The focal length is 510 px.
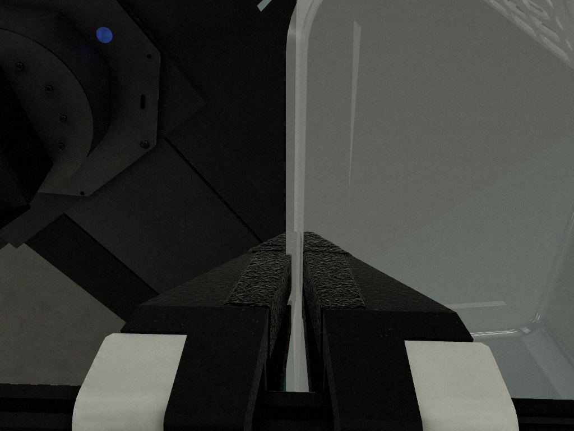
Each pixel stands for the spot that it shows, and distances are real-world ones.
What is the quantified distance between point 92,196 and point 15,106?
0.16 m

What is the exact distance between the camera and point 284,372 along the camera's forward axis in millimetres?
141

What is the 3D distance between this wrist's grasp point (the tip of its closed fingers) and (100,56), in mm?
320

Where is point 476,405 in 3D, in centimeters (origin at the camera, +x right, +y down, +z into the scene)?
(3.1, 3.1, 8.2)

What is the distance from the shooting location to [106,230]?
518mm

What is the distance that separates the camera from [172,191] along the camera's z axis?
0.51 meters

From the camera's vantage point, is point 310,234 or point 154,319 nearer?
point 154,319

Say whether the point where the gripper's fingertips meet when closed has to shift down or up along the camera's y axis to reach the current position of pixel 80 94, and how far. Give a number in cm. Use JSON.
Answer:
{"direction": "up", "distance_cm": 9.7}

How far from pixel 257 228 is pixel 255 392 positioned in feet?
1.49

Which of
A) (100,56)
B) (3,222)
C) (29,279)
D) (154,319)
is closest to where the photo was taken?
(154,319)

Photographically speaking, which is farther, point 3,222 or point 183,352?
point 3,222

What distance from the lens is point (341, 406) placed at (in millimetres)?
81

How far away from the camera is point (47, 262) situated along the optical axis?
137.8 centimetres

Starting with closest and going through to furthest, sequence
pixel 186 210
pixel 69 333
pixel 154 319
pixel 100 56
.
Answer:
pixel 154 319 → pixel 100 56 → pixel 186 210 → pixel 69 333

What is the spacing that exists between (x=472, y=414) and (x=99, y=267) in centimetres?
51.3

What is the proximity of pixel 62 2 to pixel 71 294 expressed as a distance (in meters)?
1.20

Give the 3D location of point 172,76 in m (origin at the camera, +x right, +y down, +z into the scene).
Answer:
(-0.099, -0.121, 0.441)

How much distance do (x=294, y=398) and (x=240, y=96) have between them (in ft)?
1.32

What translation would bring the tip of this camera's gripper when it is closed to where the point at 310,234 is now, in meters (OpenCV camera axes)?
(0.003, -0.005, -0.005)

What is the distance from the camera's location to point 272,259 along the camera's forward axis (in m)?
0.14

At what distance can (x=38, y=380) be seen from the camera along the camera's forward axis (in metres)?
1.59

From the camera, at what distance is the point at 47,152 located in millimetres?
379

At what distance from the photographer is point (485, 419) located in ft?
0.26

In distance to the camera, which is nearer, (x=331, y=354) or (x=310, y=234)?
(x=331, y=354)

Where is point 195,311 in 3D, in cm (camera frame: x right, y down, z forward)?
(-1.8, 1.9, 10.0)

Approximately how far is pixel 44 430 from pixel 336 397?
0.05m

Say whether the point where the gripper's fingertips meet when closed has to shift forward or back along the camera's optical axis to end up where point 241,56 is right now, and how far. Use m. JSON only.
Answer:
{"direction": "forward", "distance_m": 0.278}
